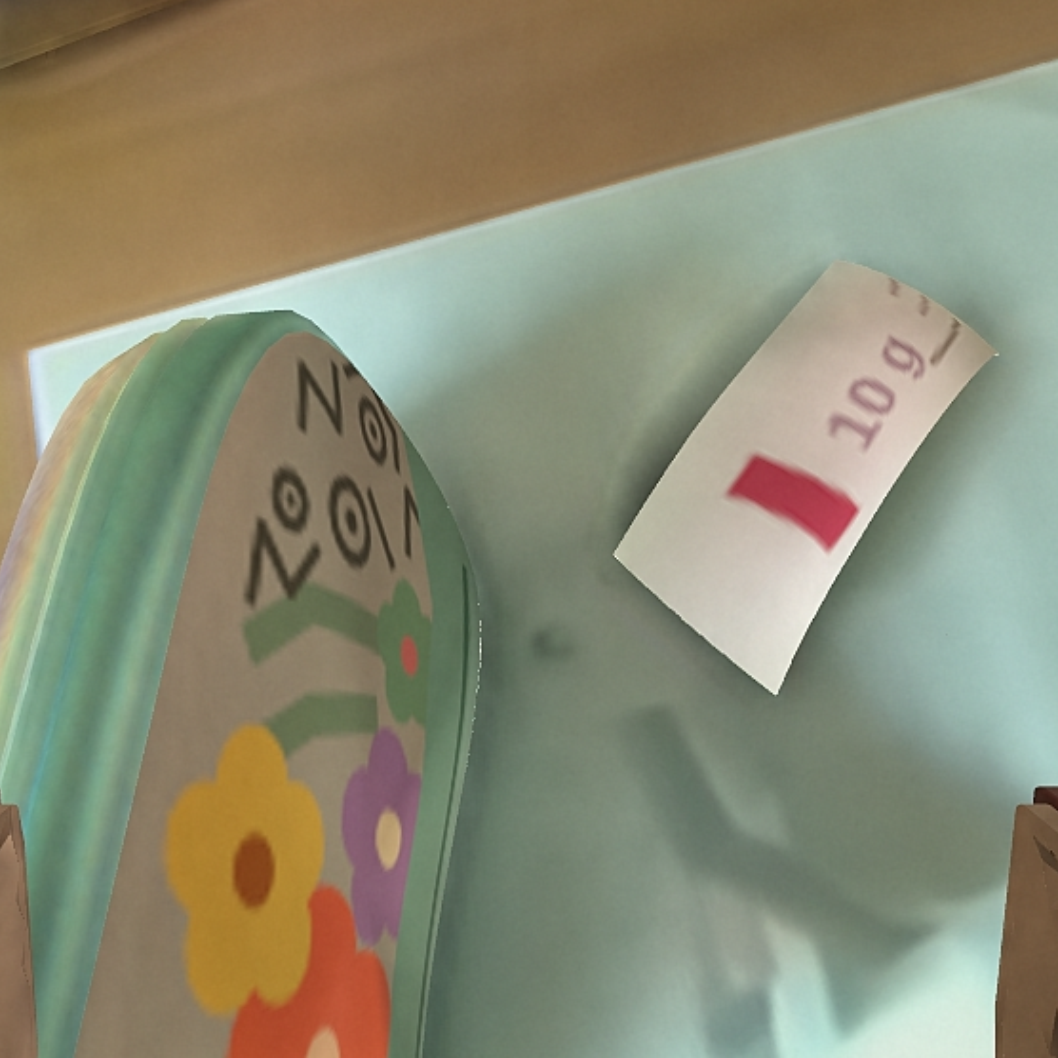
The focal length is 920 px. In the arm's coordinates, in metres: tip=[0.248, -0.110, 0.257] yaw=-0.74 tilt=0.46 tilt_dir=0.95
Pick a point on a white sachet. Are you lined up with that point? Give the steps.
White sachet: at (775, 526)
Spot straight below the gripper: (543, 847)
Error right in the picture ≈ 0.059 m
Error up in the picture ≈ 0.075 m
Picture right, in the arm's axes = (cos(yaw), sin(yaw)) = (cos(-0.74), sin(-0.74)) = (0.738, -0.674)
Picture up, in the arm's axes = (-sin(yaw), cos(yaw)) = (0.674, 0.738)
Move = error right × picture right + error up × picture up = 0.059 × (0.738, -0.674) + 0.075 × (0.674, 0.738) = (0.094, 0.016) m
Goal = tip + move = (0.248, -0.110) + (0.094, 0.016) = (0.342, -0.094) m
Distance to move = √(0.094² + 0.016²) = 0.095 m
Lined up (within 0.02 m)? 0.095 ≥ 0.02, so no
